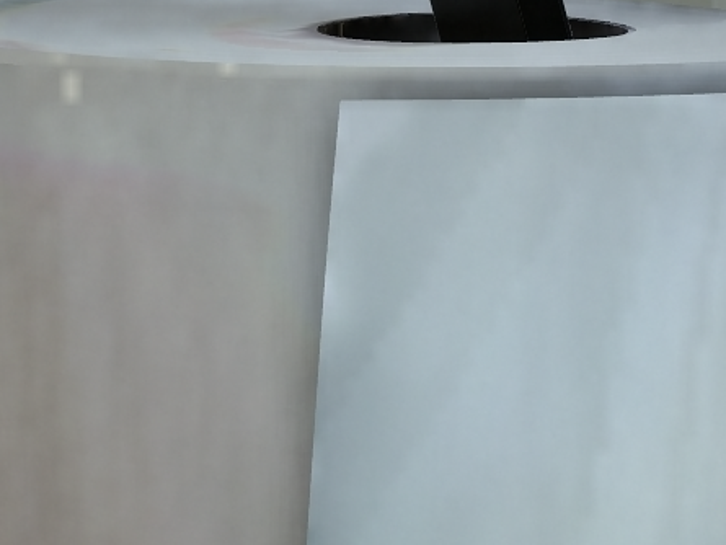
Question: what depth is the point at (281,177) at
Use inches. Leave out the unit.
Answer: 15.5

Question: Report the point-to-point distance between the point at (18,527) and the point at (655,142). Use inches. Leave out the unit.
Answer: 3.9

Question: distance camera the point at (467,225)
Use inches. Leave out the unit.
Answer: 14.5

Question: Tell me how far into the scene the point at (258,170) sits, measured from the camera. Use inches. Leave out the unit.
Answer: 15.5

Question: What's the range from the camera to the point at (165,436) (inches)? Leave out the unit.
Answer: 15.9

